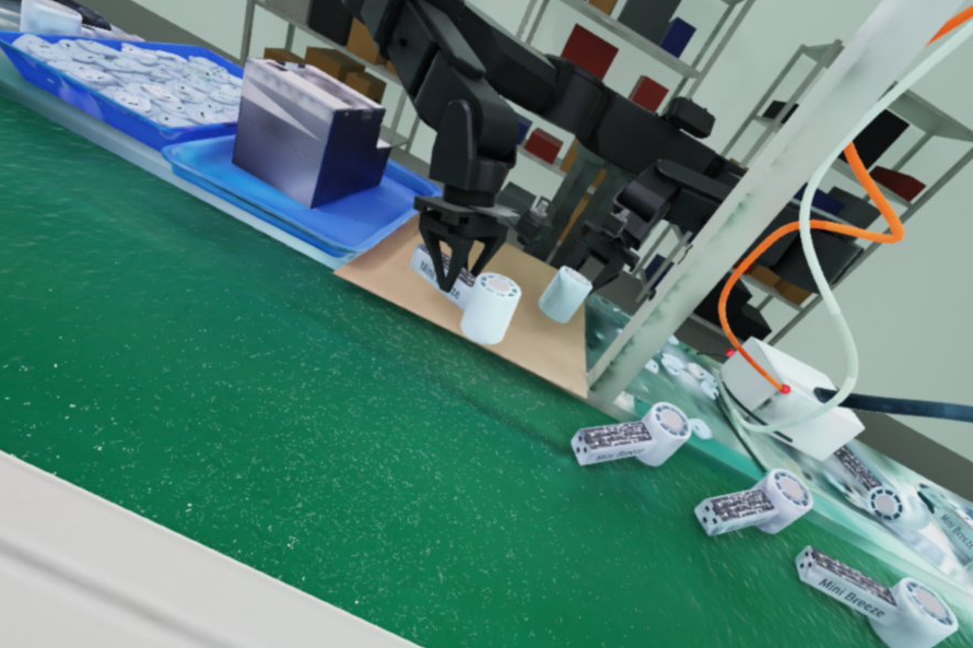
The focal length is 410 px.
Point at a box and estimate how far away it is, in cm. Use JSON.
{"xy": [285, 107], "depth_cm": 51.0}
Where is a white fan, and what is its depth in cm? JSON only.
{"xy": [569, 298], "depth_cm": 55.5}
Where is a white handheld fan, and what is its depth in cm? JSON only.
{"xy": [912, 612], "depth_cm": 44.4}
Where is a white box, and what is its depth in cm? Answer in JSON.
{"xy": [818, 429], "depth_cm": 66.9}
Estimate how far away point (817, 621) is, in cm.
44.6
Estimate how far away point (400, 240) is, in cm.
61.2
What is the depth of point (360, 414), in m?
0.383
